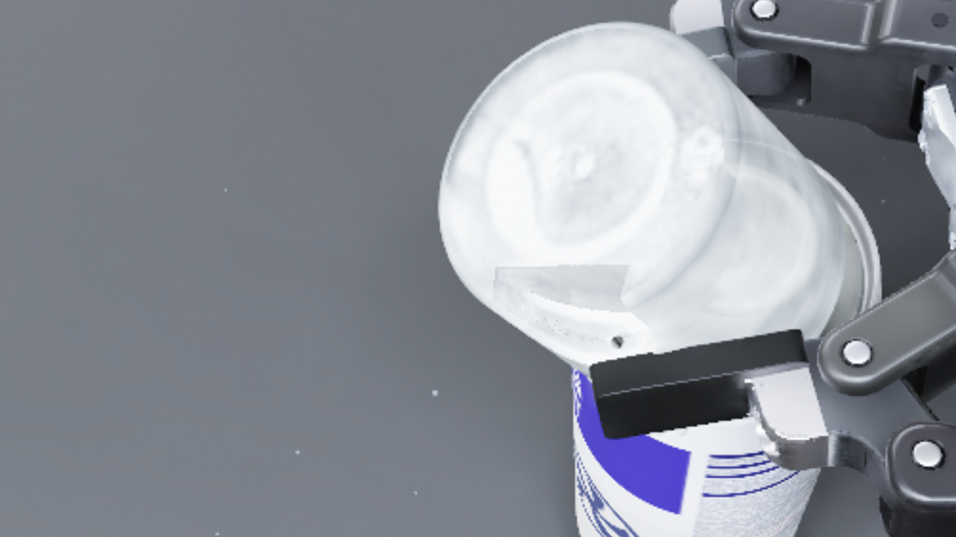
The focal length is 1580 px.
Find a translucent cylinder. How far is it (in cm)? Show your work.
Pixel: (562, 229)
Opposite edges: (529, 335), (755, 108)
Size in pixels = sqrt((755 - 529)**2 + (335 - 108)**2) = 320 px
Actual size ~ 5.6 cm
Distance from the camera = focal length * actual size / size in pixels = 1580 * 5.6 / 320 = 27.6 cm
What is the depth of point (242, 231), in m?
0.520
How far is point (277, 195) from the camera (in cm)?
52.4
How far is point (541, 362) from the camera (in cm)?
48.2
